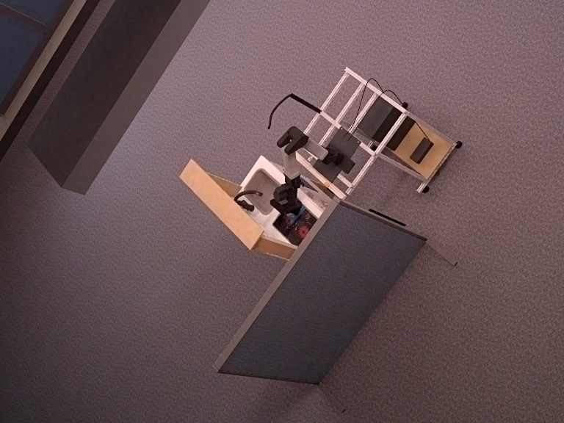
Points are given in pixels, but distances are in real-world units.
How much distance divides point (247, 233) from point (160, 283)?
190.4cm

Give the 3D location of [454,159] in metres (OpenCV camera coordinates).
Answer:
(0.938, -0.282, 4.714)

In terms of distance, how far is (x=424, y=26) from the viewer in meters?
5.020

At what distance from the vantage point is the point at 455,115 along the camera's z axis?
187.79 inches

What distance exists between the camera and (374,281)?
4.598 meters

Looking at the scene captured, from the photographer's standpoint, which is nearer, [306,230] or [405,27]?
[306,230]

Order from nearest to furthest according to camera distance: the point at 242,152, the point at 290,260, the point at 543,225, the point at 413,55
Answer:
1. the point at 290,260
2. the point at 543,225
3. the point at 413,55
4. the point at 242,152

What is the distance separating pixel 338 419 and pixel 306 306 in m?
0.827

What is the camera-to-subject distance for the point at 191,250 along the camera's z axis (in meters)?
5.704

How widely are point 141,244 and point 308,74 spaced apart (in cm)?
166.7

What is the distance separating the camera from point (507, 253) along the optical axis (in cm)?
441.4

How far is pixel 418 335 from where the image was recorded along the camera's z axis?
460.4cm

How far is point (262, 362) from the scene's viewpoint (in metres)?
4.384

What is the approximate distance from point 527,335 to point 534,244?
0.456 meters

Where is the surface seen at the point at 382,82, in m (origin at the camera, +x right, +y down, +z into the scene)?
(0.596, -0.760, 5.105)

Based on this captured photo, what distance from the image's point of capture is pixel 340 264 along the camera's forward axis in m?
4.300

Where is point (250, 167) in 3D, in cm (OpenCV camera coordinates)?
(-20.1, -28.1, 556.2)

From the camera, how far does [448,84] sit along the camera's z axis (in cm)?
484.1

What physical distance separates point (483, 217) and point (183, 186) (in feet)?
7.214

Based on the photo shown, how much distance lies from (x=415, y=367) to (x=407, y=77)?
1.660 m

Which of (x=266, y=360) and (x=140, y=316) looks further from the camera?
(x=140, y=316)

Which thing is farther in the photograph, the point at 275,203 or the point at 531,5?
the point at 531,5

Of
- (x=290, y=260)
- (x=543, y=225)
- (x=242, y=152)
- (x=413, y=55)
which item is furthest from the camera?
(x=242, y=152)
